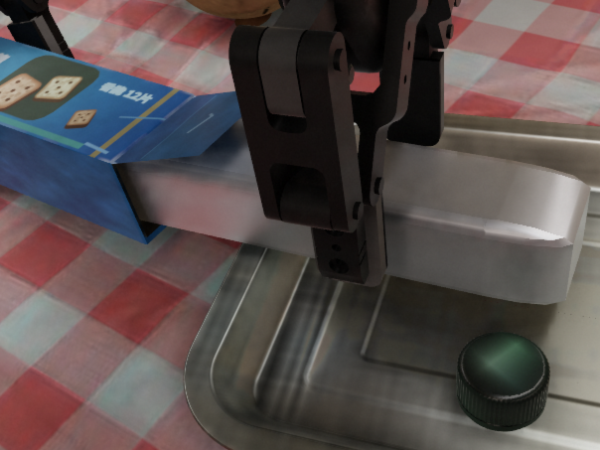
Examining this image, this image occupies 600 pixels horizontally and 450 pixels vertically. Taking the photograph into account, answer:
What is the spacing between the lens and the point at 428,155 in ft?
0.980

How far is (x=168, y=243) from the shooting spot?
366mm

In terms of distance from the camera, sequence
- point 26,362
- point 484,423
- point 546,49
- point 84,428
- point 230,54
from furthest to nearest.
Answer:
point 546,49 > point 26,362 > point 84,428 > point 484,423 > point 230,54

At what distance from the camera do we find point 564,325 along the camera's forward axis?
1.005ft

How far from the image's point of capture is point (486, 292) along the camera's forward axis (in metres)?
0.293

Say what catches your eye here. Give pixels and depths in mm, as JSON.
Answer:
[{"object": "silver-grey block", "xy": [505, 257], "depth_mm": 276}]

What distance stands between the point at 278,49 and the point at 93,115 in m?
0.172

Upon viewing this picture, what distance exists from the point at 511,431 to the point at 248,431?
86 mm

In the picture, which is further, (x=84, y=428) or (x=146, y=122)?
(x=146, y=122)

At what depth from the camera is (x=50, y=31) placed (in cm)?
38.5

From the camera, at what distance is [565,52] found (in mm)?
436

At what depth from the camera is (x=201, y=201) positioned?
0.320 metres

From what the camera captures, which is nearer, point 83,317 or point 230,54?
point 230,54

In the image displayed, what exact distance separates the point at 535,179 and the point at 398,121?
59 mm

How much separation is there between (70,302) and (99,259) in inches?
1.03

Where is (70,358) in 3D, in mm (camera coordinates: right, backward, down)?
(-90, -323, 52)

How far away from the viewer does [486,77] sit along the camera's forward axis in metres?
0.428

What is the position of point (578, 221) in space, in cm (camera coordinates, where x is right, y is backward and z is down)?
(8.9, -27.3, -0.1)
